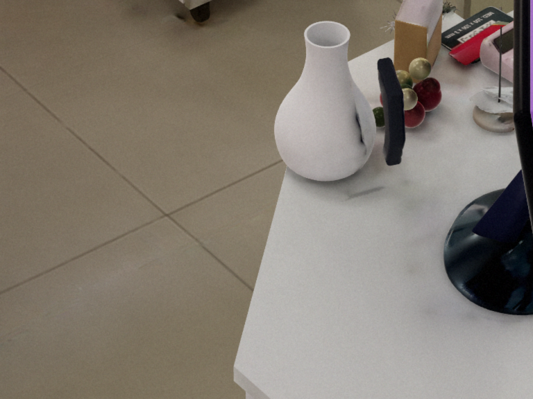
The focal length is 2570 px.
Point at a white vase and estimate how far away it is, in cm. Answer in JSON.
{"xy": [328, 123], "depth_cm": 326.7}
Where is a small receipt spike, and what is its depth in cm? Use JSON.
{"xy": [500, 107], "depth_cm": 342.5}
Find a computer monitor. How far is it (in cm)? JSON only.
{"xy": [510, 262], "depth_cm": 319.4}
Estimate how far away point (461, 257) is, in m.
3.210
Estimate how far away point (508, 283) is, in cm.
317.1
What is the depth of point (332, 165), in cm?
329.0
